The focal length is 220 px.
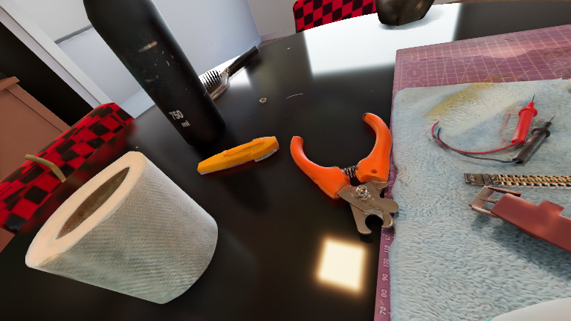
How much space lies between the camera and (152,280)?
0.526 ft

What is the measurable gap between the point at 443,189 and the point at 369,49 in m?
0.310

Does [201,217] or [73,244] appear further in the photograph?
[201,217]

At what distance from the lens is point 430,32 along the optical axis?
368mm

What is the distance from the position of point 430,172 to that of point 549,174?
0.073 metres

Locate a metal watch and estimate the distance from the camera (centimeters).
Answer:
(526, 182), 15.9 centimeters

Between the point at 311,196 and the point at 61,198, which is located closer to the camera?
the point at 311,196

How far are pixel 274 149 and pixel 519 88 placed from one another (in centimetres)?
26.1

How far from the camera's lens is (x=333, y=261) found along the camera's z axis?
17.0cm

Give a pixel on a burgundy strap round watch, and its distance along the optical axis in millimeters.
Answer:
(534, 223), 123 millimeters

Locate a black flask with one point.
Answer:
(151, 55)

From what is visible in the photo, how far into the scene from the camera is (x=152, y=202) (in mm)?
150

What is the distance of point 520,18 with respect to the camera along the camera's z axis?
31.7 cm

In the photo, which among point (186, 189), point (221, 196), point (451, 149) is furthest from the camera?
point (186, 189)

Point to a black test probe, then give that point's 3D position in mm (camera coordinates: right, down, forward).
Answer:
[524, 151], at (184, -7, 169)

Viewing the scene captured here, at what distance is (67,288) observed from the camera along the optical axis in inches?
8.97

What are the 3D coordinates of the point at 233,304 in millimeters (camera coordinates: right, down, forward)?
(-40, 112, 170)

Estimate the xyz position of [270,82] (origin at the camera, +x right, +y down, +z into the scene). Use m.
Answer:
(-0.029, -0.148, 0.418)

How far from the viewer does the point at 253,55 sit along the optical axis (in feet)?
1.715

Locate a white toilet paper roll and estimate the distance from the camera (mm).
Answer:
(131, 233), 138 mm

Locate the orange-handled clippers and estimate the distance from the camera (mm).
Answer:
[361,206], 182 mm

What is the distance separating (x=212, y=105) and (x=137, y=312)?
25.1 centimetres

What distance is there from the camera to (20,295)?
240 millimetres
